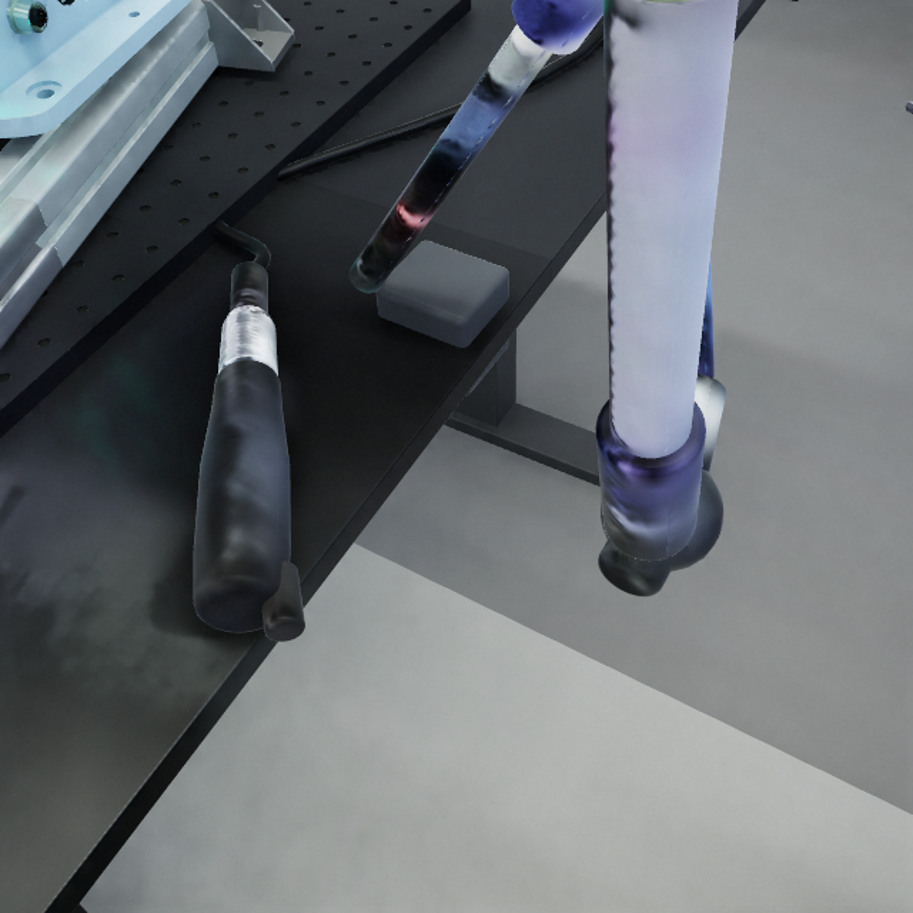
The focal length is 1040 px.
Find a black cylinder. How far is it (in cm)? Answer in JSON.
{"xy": [228, 587], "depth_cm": 35.7}
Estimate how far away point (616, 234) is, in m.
0.184
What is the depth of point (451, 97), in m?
0.629
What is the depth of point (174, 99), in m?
0.578
